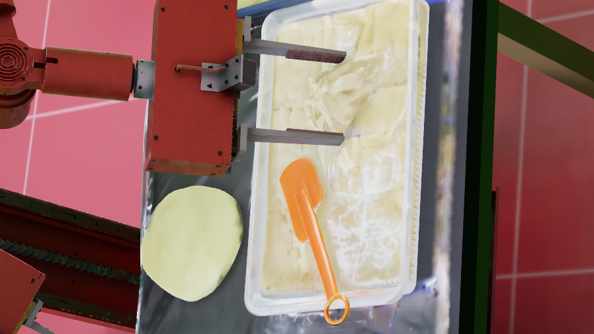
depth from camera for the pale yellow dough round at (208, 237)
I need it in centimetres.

170

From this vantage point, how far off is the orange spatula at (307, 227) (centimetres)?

157

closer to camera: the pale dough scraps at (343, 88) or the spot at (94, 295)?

pale dough scraps at (343, 88)

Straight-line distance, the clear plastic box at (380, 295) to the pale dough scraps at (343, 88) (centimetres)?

20

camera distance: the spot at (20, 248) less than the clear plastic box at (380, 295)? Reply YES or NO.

NO

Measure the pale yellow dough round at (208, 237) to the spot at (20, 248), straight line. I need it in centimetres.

60

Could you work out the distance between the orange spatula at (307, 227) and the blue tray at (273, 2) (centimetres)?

24

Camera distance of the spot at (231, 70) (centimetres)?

153

